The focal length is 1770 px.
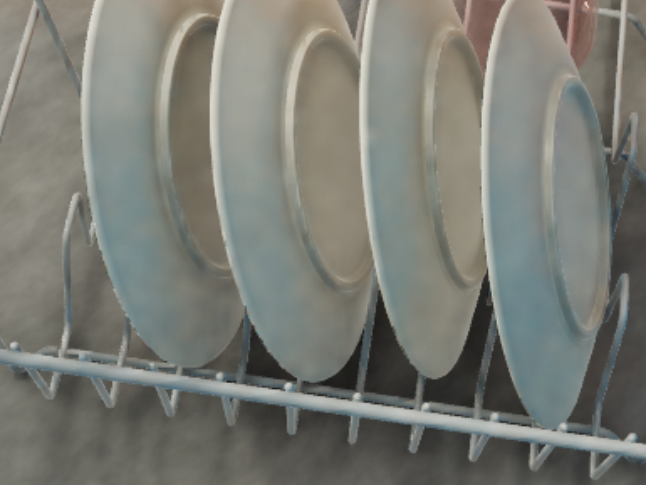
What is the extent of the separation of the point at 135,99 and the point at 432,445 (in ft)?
0.67

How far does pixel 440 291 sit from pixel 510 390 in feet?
0.32

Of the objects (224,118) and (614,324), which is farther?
(614,324)

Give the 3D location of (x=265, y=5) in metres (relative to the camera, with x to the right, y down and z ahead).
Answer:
(-0.022, -0.092, 0.691)

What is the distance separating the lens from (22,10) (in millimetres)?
878

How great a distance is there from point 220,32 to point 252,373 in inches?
6.92

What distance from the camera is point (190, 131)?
2.329ft

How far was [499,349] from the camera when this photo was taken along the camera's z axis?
0.79 metres

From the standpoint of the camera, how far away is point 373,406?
63.8 centimetres

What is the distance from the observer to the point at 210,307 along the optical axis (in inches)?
28.56

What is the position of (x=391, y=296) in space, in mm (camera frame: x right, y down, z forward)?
(26, 20, 670)

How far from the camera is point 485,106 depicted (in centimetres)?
65.2

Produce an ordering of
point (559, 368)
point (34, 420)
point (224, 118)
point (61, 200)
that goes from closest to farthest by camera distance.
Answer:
point (224, 118), point (559, 368), point (34, 420), point (61, 200)

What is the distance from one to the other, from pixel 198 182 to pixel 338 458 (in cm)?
13.6

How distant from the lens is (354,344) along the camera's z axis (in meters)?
0.77

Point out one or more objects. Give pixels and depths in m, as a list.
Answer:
- white dish rack (475, 428): 0.636 m
- white plate (430, 145): 0.682 m

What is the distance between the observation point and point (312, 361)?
28.25 inches

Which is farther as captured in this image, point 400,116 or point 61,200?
point 61,200
